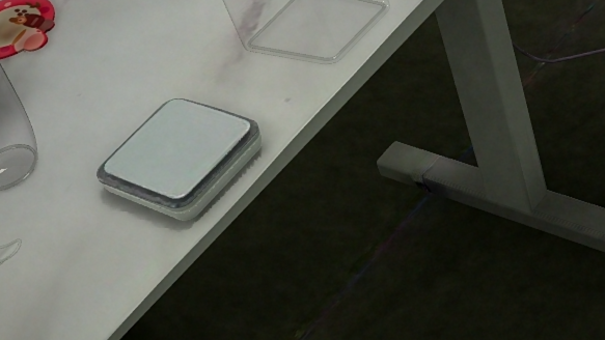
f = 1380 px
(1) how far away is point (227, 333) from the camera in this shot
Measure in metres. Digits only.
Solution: 2.08
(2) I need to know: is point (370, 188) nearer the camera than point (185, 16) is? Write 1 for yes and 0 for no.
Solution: 0
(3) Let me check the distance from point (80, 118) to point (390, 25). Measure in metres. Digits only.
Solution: 0.31
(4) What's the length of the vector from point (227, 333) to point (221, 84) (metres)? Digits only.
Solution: 0.84
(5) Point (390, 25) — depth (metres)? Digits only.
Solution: 1.30
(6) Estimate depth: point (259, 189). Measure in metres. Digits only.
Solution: 1.21
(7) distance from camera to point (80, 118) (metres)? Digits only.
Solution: 1.33
